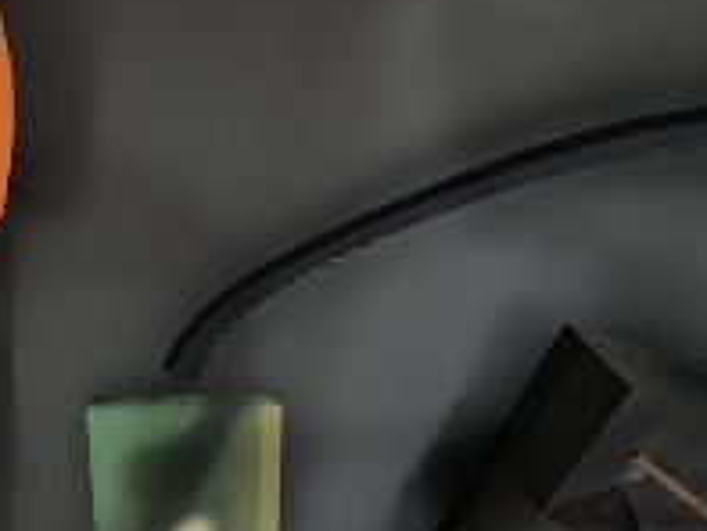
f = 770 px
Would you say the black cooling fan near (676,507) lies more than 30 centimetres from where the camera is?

No.

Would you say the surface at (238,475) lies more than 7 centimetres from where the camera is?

Yes.

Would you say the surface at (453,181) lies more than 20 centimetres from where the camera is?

No.

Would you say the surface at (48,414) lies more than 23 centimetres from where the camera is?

No.

